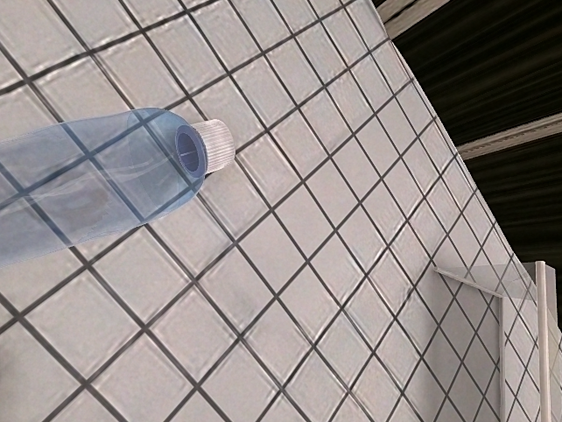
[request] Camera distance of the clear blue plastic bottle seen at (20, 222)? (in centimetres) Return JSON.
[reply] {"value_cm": 14.0}
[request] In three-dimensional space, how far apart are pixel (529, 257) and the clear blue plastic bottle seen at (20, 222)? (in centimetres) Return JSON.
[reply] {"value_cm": 109.1}
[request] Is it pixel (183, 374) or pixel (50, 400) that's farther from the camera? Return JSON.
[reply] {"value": "pixel (183, 374)"}
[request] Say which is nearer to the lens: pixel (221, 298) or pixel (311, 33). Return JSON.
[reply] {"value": "pixel (221, 298)"}
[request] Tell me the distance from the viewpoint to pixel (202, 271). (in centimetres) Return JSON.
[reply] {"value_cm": 23.3}
